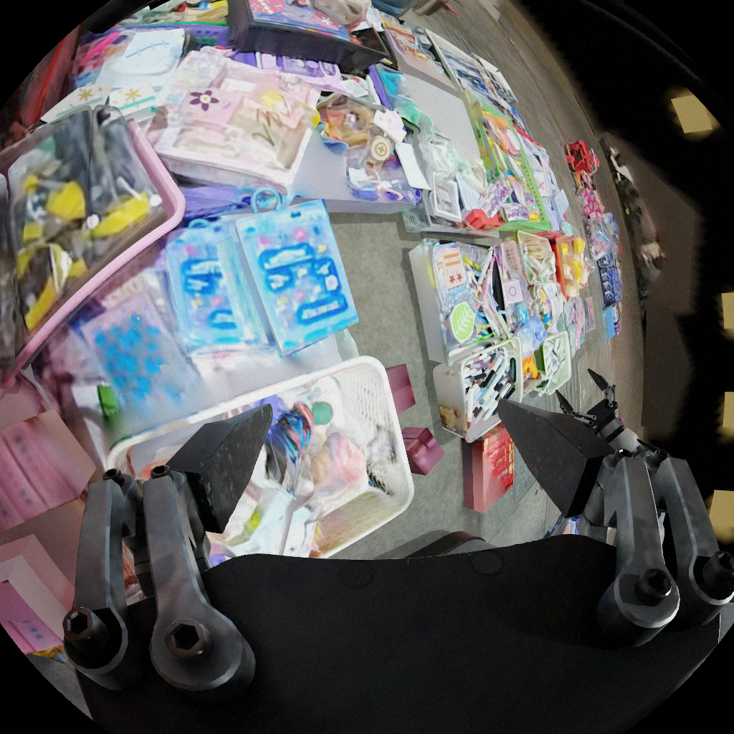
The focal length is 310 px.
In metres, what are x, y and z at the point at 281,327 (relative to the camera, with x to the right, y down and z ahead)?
(-0.074, -0.034, 0.258)

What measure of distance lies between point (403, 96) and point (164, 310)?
59.5 cm

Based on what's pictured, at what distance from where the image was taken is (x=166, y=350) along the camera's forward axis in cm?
26.3

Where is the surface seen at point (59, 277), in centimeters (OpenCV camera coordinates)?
(-23.9, -6.9, 14.6)

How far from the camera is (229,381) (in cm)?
29.2

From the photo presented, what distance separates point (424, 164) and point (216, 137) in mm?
389

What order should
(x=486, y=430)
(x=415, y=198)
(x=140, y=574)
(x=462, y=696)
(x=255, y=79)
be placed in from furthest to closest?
(x=486, y=430) > (x=415, y=198) > (x=255, y=79) > (x=140, y=574) > (x=462, y=696)

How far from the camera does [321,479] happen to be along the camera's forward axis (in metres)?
0.296

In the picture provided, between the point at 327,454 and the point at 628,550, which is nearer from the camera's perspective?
the point at 628,550

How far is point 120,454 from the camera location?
0.556 ft

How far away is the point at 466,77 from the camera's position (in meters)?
0.704

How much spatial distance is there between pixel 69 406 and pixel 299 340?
0.239 meters

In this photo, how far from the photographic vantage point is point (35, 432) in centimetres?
11.3

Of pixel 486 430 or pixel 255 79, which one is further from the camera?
pixel 486 430

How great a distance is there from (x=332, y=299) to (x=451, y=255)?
364 millimetres

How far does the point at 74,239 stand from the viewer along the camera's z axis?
0.151 m

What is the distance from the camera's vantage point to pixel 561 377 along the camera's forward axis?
100.1 centimetres

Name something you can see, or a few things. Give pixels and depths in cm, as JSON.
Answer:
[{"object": "light blue packet", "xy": [215, 284], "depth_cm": 26.6}, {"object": "pink box", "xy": [37, 455], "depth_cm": 10.6}, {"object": "pink-rimmed container", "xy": [47, 240], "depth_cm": 13.2}]
